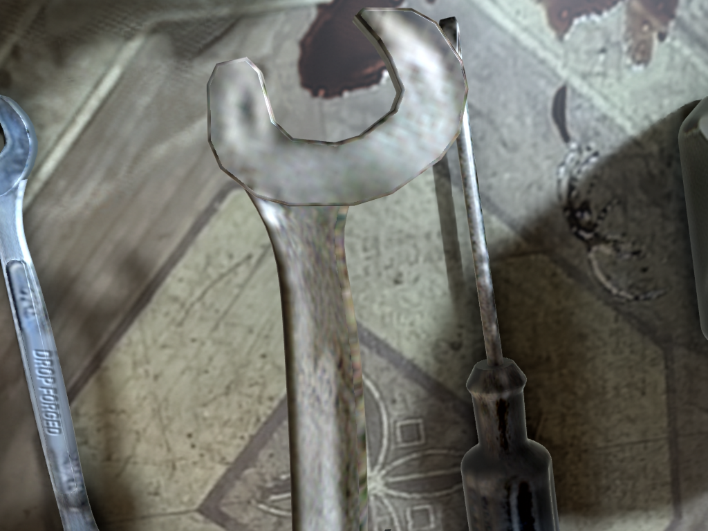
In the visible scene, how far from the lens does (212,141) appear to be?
8.4cm

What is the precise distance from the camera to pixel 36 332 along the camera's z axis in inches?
9.10

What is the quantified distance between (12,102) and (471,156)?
0.447ft

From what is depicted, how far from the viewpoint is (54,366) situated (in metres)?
0.23

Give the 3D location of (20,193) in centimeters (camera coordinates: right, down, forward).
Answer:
(-10.0, -2.2, 22.5)

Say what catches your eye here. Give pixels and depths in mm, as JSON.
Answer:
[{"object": "silver combination wrench", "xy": [46, 356], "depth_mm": 233}]

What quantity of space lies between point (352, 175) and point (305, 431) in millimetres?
31

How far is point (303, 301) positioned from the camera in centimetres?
8.8

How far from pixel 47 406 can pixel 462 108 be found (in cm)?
19.5

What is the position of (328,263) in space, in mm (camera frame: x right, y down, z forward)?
(-3, 0, 87)

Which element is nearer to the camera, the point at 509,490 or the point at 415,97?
the point at 415,97

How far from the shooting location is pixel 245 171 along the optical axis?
8.5 cm

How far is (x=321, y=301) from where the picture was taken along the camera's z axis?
0.09m

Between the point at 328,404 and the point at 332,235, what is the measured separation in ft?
0.07

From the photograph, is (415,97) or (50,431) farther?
(50,431)

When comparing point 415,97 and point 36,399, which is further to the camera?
point 36,399

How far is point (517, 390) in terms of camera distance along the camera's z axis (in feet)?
0.75

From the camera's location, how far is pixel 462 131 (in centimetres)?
21.9
